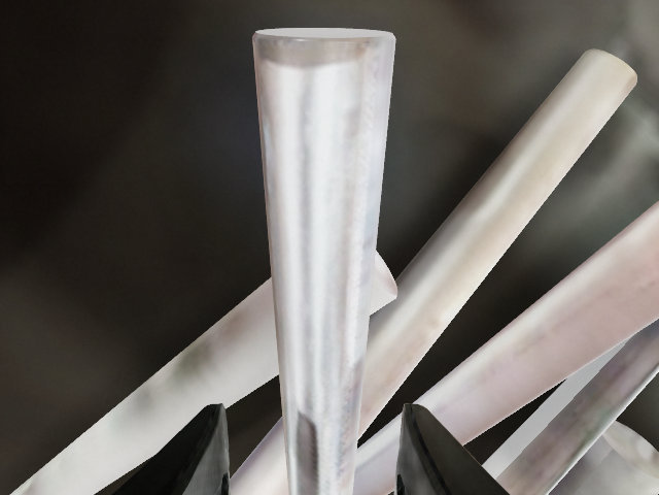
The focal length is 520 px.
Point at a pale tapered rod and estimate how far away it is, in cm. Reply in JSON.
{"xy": [394, 328], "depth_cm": 13.0}
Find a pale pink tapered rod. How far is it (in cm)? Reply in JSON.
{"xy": [616, 315], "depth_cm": 12.5}
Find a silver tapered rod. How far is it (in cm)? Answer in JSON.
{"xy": [330, 216], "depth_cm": 8.8}
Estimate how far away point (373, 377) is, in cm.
13.3
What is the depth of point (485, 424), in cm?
14.0
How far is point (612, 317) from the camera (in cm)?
12.5
